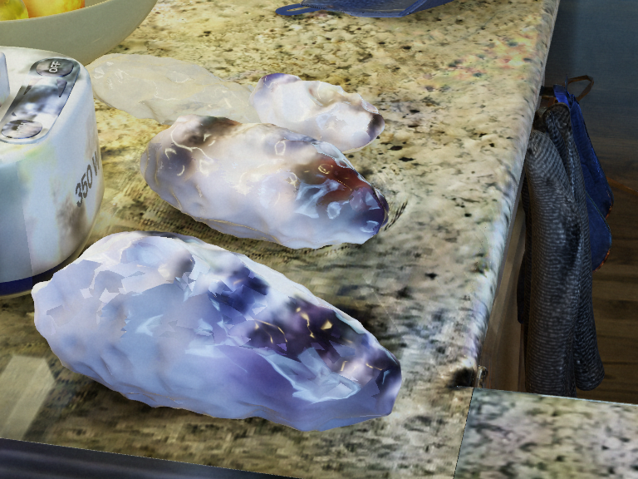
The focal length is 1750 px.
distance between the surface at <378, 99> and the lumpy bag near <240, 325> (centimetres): 49
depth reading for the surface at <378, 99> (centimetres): 155
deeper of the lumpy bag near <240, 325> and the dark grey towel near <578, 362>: dark grey towel
